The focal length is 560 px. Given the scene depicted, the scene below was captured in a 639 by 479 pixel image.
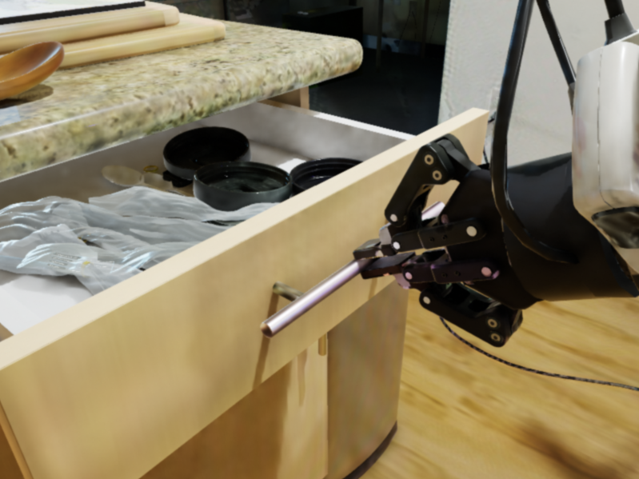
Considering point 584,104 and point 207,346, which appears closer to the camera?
point 584,104

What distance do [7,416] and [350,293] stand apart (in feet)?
0.85

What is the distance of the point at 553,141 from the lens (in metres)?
1.70

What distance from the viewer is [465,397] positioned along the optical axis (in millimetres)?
1297

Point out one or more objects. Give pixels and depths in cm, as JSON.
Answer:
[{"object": "wrapped utensil", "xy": [20, 217], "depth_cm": 48.1}, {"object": "clear plastic wrapper", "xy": [61, 261], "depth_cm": 42.2}, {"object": "larger wooden cutting board", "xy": [180, 36], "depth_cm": 58.9}, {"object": "black lid", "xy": [224, 192], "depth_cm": 50.0}, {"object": "smaller wooden cutting board", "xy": [11, 41], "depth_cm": 49.4}]

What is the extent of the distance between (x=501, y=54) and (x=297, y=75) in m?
1.33

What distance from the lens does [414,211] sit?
34.3 centimetres

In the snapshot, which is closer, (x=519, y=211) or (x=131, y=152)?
(x=519, y=211)

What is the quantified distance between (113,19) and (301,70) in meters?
0.19

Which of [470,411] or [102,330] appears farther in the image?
[470,411]

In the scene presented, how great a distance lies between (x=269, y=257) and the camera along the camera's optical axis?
34.8cm

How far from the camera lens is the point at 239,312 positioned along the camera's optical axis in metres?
0.34

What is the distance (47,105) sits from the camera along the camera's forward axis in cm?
41.8

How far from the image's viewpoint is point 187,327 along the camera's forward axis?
0.31 metres

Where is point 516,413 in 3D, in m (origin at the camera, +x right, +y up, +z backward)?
(0.449, -0.398, -1.253)

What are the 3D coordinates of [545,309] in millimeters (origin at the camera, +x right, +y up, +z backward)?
(649, -203, -1590)

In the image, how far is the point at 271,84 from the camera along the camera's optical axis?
1.774 ft

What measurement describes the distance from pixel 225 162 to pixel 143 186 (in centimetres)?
8.9
